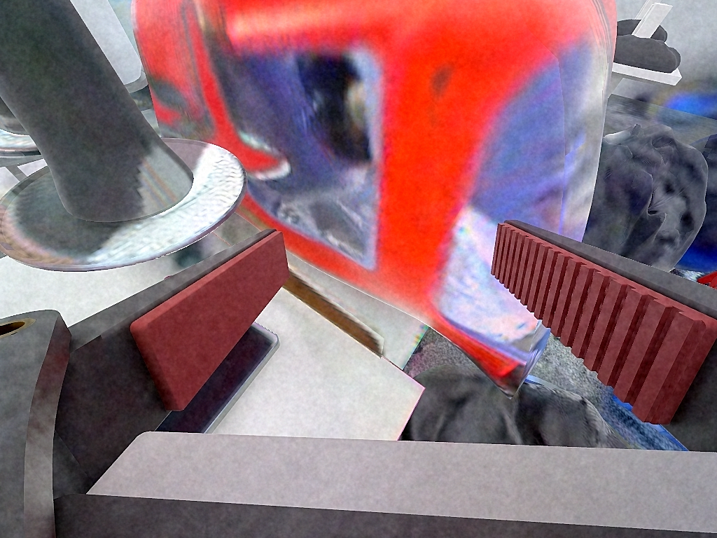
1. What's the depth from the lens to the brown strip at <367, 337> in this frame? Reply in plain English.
The distance from the camera to the brown strip at <367, 337> comes out to 325 mm.
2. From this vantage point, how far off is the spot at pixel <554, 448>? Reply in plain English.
In camera coordinates, the spot at pixel <554, 448> has a depth of 21 mm.
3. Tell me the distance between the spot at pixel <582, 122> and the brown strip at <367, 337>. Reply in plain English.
The real-world distance between the spot at pixel <582, 122> and the brown strip at <367, 337> is approximately 271 mm.
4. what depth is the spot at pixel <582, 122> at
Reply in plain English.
The spot at pixel <582, 122> has a depth from the camera of 131 mm.
